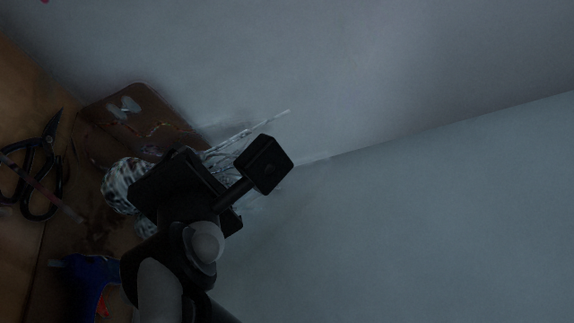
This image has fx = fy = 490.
Find how much deeper the black scissors at (48, 146) is than the long thin stick at (77, 218) in this image. Answer: Roughly 7.3 inches farther from the camera.
Find how much deeper the blue glue gun at (88, 270) is than the spot at pixel (173, 216) in this image. Answer: Roughly 5.2 inches farther from the camera.
Find how much deeper the spot at pixel (117, 309) is than the spot at pixel (197, 310) in this image. Answer: Roughly 11.3 inches farther from the camera.
Can you see whether the spot at pixel (228, 313) or the spot at pixel (51, 126) is farther from the camera? Answer: The spot at pixel (51, 126) is more distant.
Estimate depth: the spot at pixel (162, 118). Answer: Close to 26.7 inches.
